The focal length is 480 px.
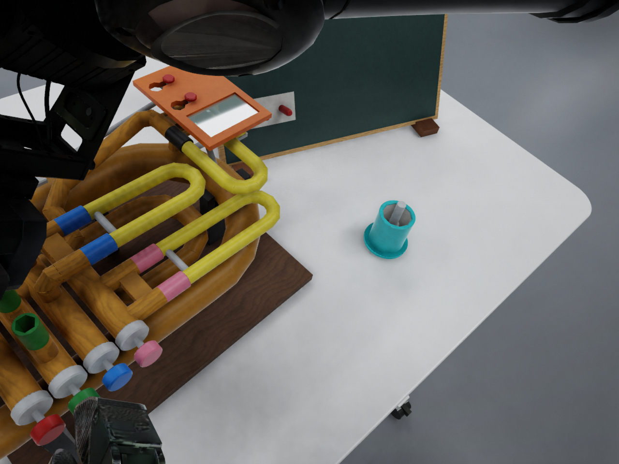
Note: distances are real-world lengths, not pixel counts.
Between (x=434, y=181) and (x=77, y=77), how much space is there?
0.511 m

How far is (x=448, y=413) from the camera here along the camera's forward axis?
1.270 meters

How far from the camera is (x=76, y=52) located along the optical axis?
18.2 cm

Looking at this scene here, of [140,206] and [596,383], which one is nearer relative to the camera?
[140,206]

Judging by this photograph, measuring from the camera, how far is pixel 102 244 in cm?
34.1

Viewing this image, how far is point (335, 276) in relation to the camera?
539 millimetres

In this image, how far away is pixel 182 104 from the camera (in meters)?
0.406

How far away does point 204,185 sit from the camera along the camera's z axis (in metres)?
0.396

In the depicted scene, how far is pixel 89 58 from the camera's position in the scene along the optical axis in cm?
18.6

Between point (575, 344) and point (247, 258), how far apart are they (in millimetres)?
1383

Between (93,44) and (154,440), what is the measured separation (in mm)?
181

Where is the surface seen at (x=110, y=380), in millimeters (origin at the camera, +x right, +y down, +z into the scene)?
(-129, 96, 310)

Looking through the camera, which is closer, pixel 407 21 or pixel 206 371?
pixel 206 371

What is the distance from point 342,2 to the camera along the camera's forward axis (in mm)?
181

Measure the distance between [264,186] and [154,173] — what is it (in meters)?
0.224

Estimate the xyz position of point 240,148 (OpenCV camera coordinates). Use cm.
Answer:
(-6.1, -7.3, 42.1)

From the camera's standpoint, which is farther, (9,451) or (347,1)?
(9,451)
